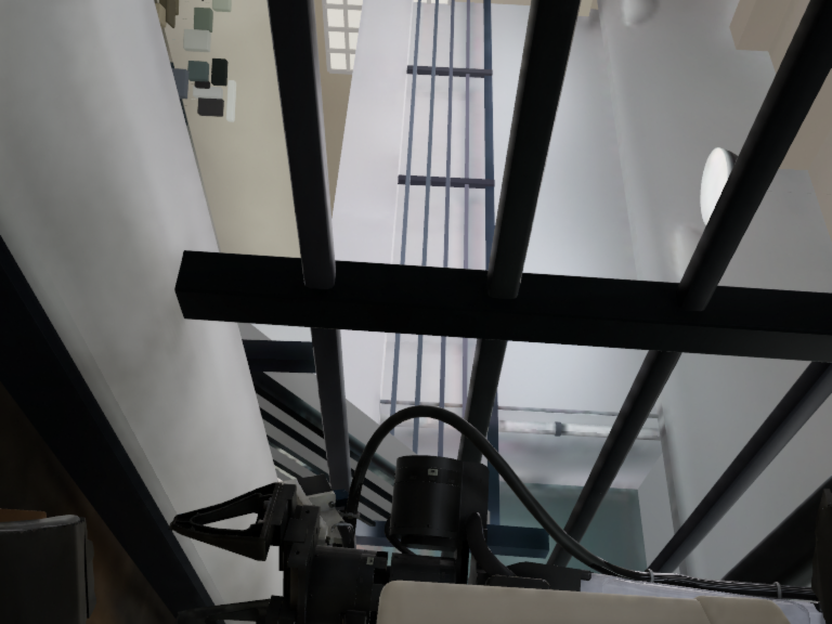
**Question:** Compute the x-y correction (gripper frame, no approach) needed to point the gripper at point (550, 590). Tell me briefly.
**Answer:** Move the gripper 0.7 inches right and 0.8 inches down.

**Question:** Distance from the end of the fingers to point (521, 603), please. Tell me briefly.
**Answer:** Distance from the fingertips to point (521, 603): 1.4 inches.

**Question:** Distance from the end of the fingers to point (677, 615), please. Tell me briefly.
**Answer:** Distance from the fingertips to point (677, 615): 2.0 inches.

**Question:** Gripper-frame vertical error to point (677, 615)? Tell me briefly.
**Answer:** The gripper should go 0.9 inches down.

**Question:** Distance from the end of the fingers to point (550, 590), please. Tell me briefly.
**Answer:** Distance from the fingertips to point (550, 590): 1.6 inches.

